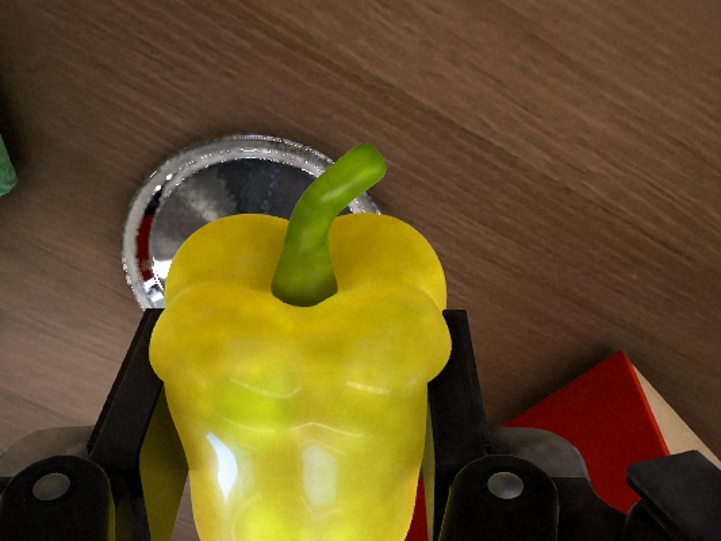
(1) Find the distance between the yellow bell pepper at pixel (299,392) and pixel (456,407).
Solution: Approximately 2.1 centimetres.
(2) Let me know the depth of pixel (559,72).
Solution: The depth is 28.5 centimetres.
(3) Report the depth value at pixel (368,445).
Solution: It's 11.9 centimetres away.
(4) If you measured straight from pixel (368,445) to pixel (303,486) with a ruler, what would you get?
Solution: Roughly 1.5 centimetres.
(5) What is the depth value of the yellow bell pepper at pixel (299,392)?
Solution: The camera is 11.7 centimetres from the yellow bell pepper at pixel (299,392).
(6) which of pixel (190,111) and pixel (456,407) does the camera see from farther away
Solution: Pixel (190,111), by depth.
